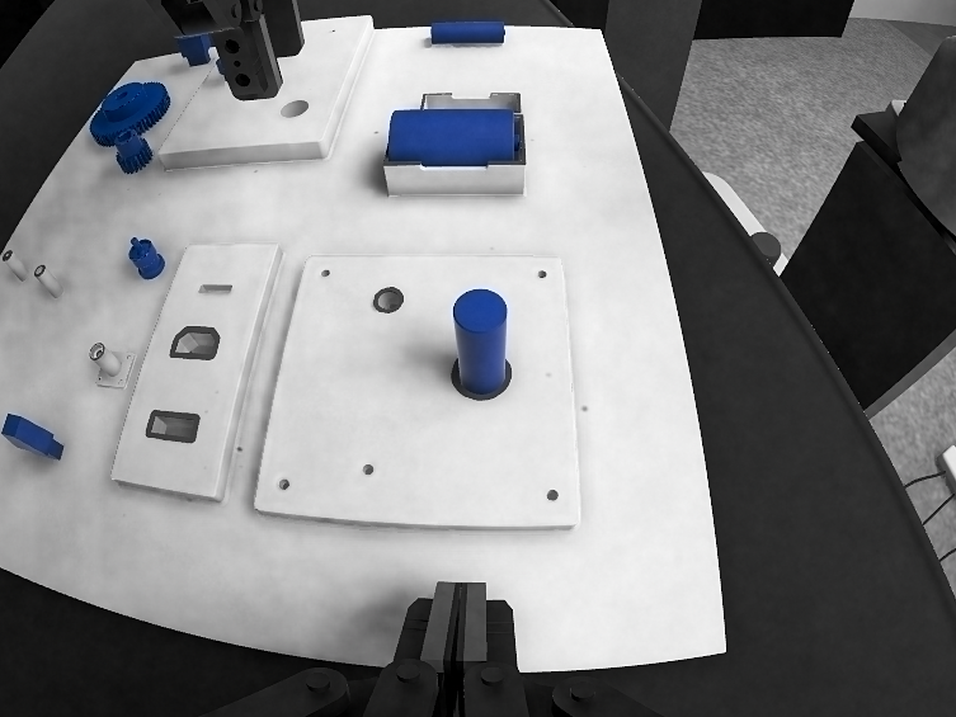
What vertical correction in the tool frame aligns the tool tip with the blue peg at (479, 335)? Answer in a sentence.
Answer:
That's 7.6 centimeters up, gripper frame.
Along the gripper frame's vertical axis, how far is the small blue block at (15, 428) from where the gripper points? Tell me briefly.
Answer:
Should be 3.4 centimeters up.
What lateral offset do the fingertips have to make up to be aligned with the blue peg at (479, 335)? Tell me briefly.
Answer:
Should be 0.5 centimeters right.
